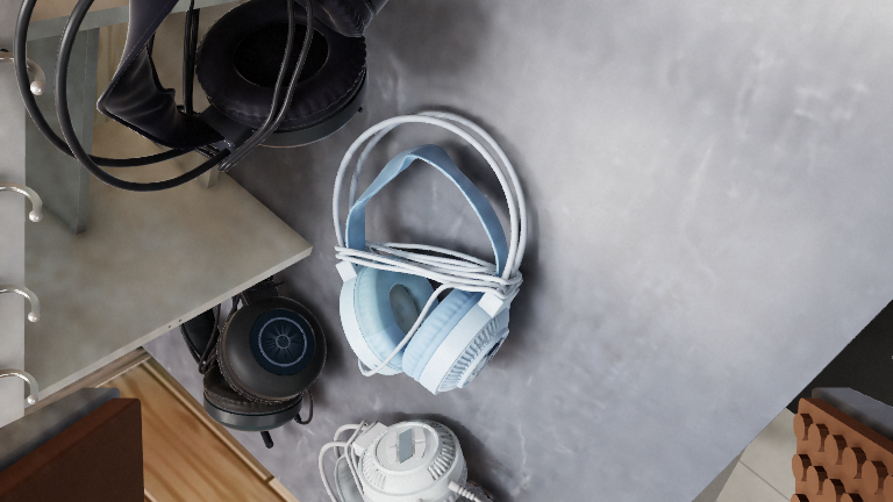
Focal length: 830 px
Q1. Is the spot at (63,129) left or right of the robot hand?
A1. left

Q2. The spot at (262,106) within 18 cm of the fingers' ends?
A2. no

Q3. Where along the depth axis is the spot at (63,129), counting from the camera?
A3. 38.7 cm

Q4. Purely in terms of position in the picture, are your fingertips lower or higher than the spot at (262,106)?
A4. lower

